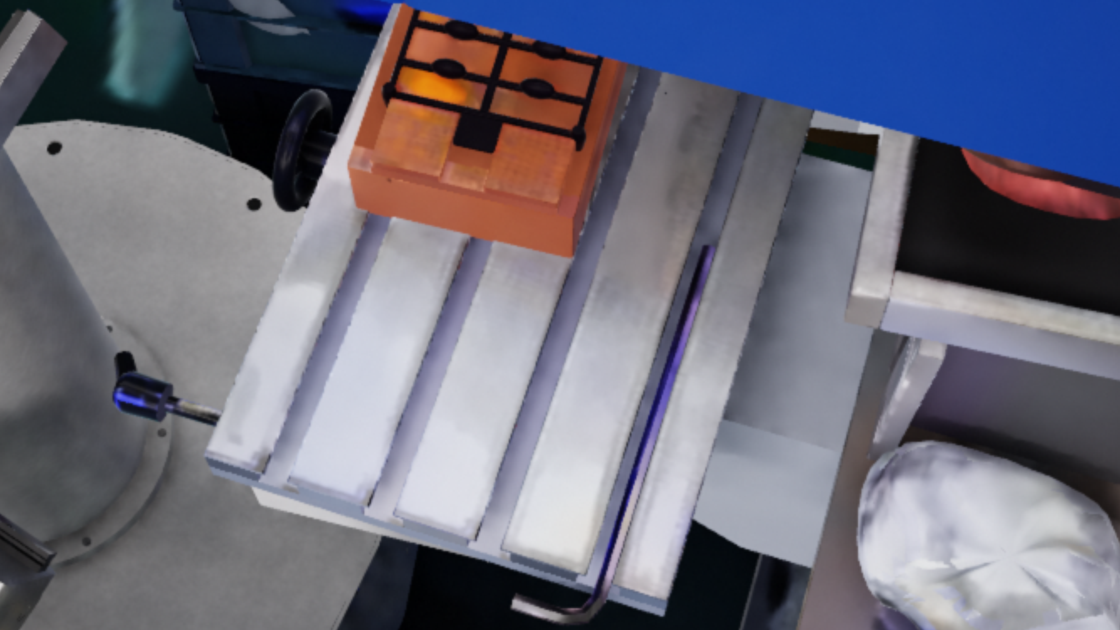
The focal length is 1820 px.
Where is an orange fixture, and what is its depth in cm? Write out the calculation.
Position in the image: (400, 173)
Edges: (367, 103), (599, 164)
Span in the image = sqrt((599 - 367)^2 + (164 - 103)^2) = 240 px
Actual span ≈ 7.5 cm
Distance from the camera = focal length * actual span / span in the image = 1820 * 7.5 / 240 = 56.9 cm
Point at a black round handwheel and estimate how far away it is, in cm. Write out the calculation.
Position in the image: (299, 150)
Edges: (278, 208), (325, 95)
Span in the image = sqrt((325 - 278)^2 + (208 - 95)^2) = 122 px
Actual span ≈ 4.4 cm
Distance from the camera = focal length * actual span / span in the image = 1820 * 4.4 / 122 = 65.6 cm
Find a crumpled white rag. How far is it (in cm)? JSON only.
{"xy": [921, 533], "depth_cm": 58.0}
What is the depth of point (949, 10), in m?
0.278
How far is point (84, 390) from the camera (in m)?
1.113
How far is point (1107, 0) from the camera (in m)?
0.265
